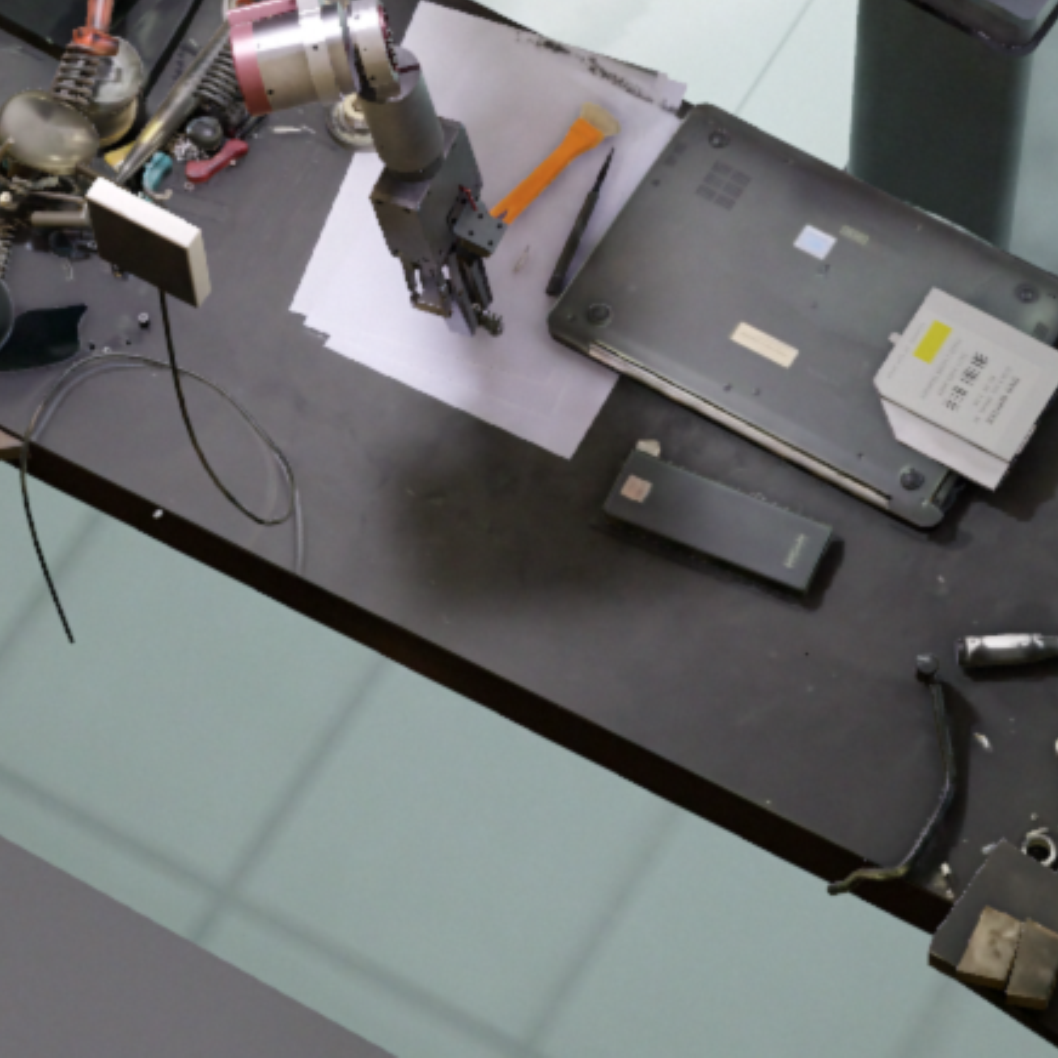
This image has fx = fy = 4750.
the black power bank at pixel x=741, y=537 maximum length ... 0.6 feet
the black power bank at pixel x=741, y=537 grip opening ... 0.2 feet
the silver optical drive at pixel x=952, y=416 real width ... 0.4 feet
